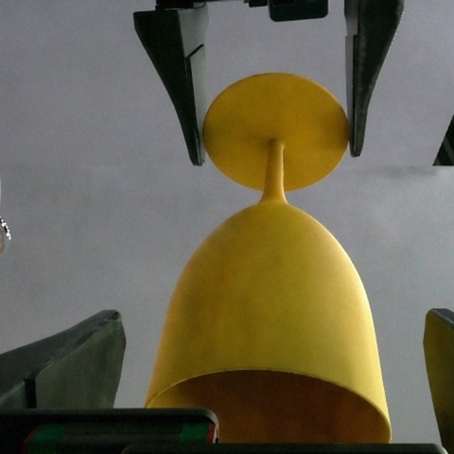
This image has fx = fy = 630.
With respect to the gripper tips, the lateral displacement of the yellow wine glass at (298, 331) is 0.7 centimetres right.
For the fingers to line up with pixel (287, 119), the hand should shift 0.7 centimetres right.
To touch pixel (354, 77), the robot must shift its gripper 3.9 centimetres right, 9.9 centimetres up and 12.8 centimetres forward.
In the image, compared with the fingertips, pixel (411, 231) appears higher.
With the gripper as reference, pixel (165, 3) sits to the left.
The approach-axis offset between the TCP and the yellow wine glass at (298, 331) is 0.6 centimetres.
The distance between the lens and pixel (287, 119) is 31.5 centimetres.
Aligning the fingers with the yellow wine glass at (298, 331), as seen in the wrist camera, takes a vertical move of 0.6 centimetres up.
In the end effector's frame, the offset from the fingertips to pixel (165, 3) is 5.9 centimetres left, 14.6 centimetres up and 17.3 centimetres forward.
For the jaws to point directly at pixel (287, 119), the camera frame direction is up.
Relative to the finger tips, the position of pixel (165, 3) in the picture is higher.
